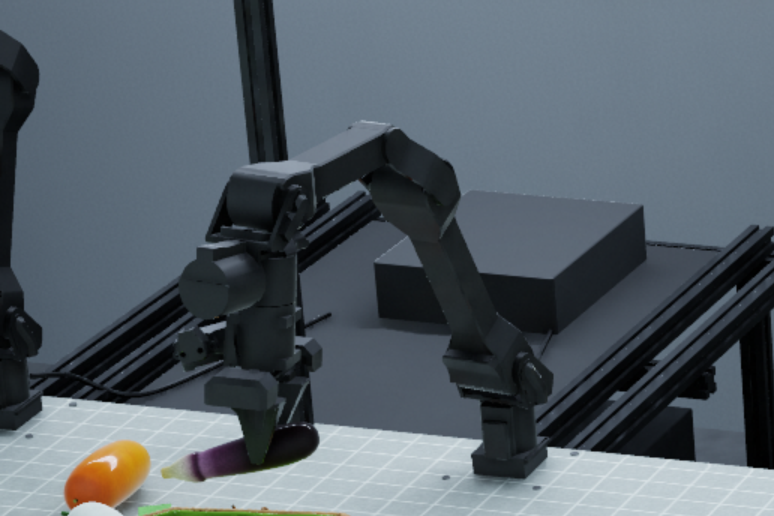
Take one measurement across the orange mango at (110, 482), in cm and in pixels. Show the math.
Physical span ≈ 5.8 cm
Edges: (90, 455), (123, 500)
Span in pixels = √((123 − 90)² + (500 − 455)²) = 56 px
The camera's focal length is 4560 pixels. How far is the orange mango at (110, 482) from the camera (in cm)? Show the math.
Depth = focal length × physical span ÷ span in pixels = 4560 × 5.8 ÷ 56 = 472.3 cm
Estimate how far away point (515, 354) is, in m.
4.658
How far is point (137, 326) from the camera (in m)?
5.260
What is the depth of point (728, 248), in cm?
535.4
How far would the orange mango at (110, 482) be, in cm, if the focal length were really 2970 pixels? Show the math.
Depth = focal length × physical span ÷ span in pixels = 2970 × 5.8 ÷ 56 = 307.6 cm
